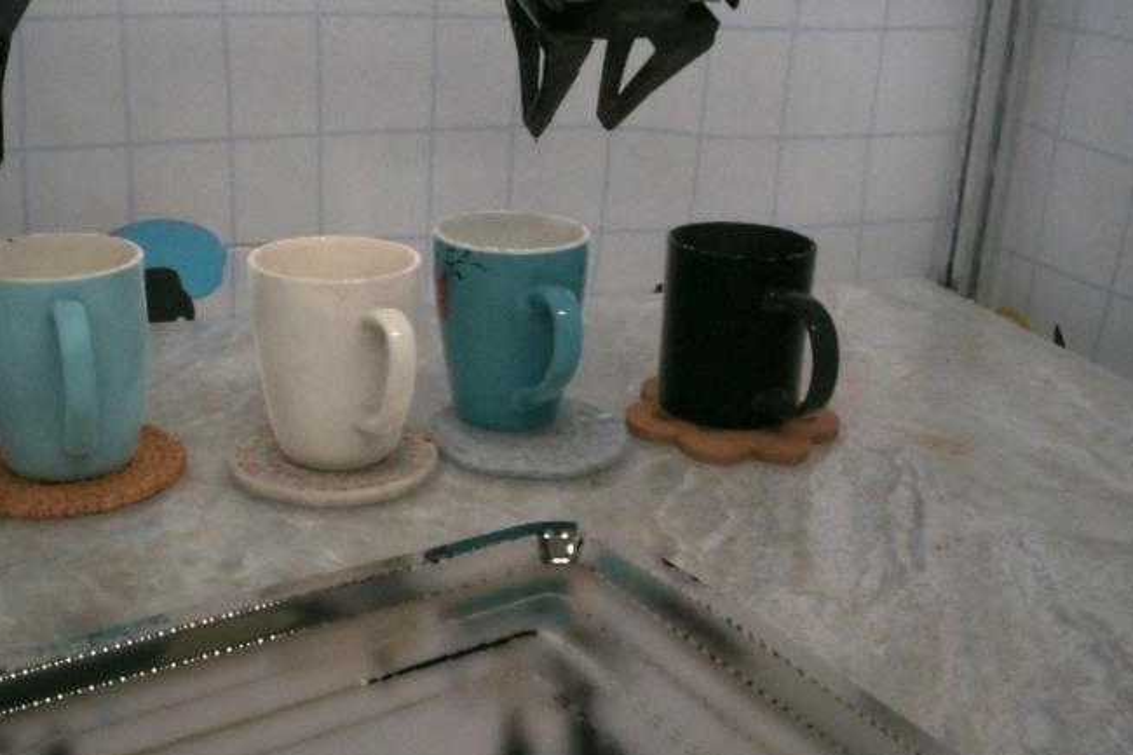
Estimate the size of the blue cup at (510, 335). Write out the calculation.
Real size ≈ 12.4 cm
Endpoints: (510, 211), (510, 431)
Size in pixels = 431 − 211 = 220 px
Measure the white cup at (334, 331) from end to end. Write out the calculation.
Real size ≈ 12.0 cm
Endpoints: (334, 235), (334, 469)
Size in pixels = 469 − 235 = 234 px
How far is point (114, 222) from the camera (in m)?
0.91
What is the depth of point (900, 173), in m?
1.09
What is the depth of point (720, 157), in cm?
103.5
